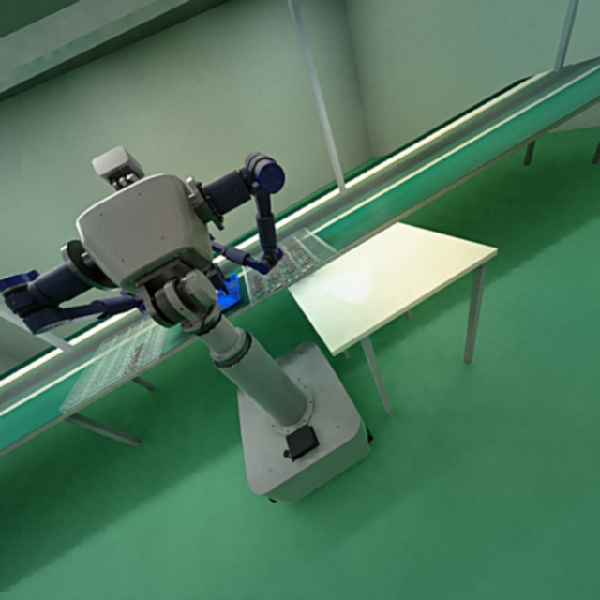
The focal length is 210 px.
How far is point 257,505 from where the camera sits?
108.3 centimetres

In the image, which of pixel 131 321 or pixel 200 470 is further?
pixel 131 321

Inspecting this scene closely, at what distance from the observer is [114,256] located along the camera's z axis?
55.4cm

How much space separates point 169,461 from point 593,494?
2076mm

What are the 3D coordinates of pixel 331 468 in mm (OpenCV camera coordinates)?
(137, 736, 936)

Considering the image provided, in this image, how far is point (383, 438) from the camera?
42.46 inches

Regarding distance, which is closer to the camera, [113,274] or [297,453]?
[113,274]

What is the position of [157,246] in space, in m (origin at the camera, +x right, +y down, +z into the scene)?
(-0.367, -0.139, 0.553)

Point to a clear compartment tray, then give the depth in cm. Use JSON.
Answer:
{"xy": [317, 252], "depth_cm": 112.8}

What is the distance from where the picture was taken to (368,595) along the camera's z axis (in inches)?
30.02

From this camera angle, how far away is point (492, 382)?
1.067 metres

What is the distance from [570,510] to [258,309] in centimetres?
223.6

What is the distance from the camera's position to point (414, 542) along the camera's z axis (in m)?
0.808

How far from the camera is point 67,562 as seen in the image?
124.7cm

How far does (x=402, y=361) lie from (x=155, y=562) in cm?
167.9

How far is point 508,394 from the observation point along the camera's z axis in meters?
1.012

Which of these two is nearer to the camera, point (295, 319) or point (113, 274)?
point (113, 274)

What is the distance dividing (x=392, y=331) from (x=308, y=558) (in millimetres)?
1217
